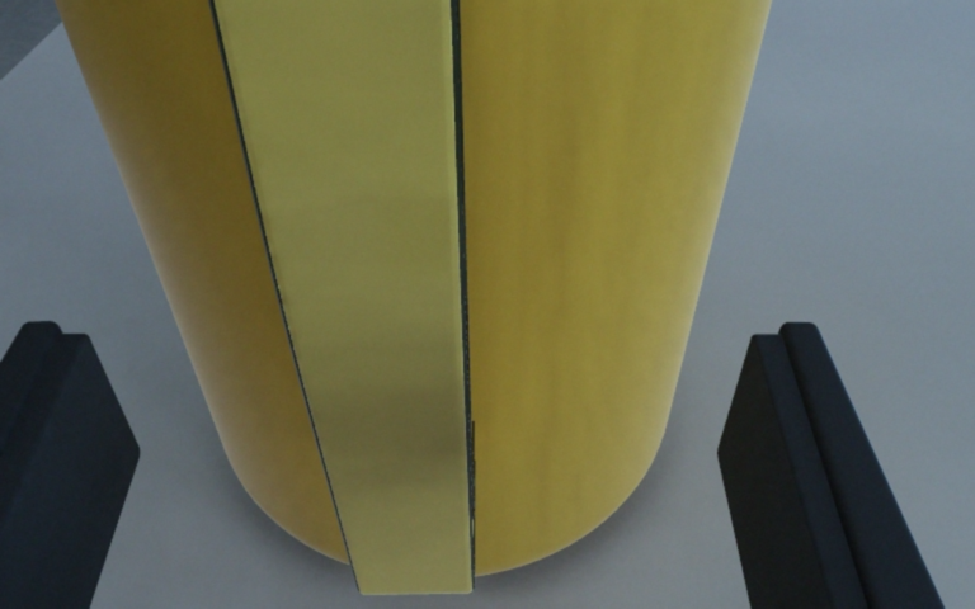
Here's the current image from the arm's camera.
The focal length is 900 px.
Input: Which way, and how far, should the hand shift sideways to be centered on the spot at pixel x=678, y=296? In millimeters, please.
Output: right by 49
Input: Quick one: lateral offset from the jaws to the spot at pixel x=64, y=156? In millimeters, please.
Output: left by 177
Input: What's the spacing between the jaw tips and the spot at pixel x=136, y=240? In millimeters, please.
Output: 282
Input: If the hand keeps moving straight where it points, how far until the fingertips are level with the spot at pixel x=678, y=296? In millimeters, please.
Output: 74
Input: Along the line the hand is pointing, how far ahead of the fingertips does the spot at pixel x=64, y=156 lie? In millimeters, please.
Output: 258
